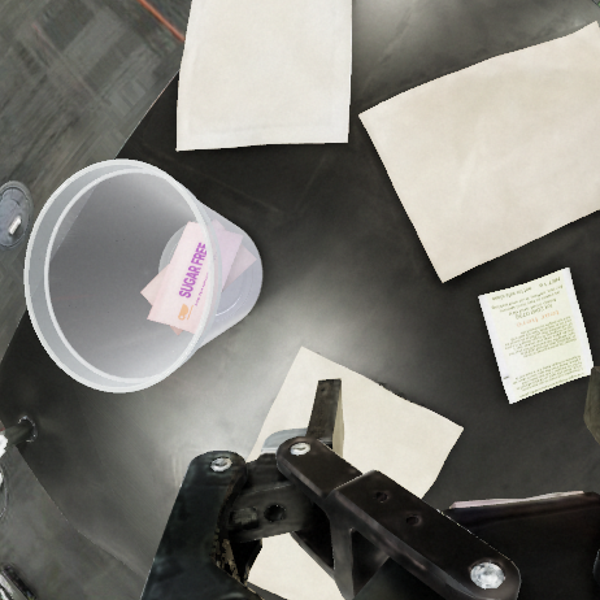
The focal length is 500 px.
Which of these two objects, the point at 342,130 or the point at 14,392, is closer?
the point at 342,130

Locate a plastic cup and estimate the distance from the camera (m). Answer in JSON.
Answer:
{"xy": [82, 334], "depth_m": 0.221}

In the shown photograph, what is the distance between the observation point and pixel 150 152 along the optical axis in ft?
0.994

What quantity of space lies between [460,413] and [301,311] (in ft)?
0.359

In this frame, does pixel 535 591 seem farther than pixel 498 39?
No

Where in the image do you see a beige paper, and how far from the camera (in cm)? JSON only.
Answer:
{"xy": [534, 129], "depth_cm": 25.2}

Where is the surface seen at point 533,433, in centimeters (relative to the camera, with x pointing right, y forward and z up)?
(13.6, 26.4, -7.8)

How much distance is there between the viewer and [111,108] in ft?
4.607

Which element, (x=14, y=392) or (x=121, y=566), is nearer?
(x=14, y=392)

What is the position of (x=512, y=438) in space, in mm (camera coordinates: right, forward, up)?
(123, 267, -81)

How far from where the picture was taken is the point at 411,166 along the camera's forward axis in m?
0.267

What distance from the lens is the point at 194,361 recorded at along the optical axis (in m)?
0.303

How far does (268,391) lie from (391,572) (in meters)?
0.220

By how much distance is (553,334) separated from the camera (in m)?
0.256

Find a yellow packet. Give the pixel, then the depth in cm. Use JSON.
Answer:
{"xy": [522, 347], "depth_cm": 26.0}

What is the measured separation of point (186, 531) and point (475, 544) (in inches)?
2.13

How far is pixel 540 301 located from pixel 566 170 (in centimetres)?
7.8

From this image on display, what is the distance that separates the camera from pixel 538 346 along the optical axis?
0.258 meters

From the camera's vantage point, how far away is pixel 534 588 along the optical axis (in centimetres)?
6.7

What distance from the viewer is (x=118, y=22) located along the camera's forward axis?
1396mm
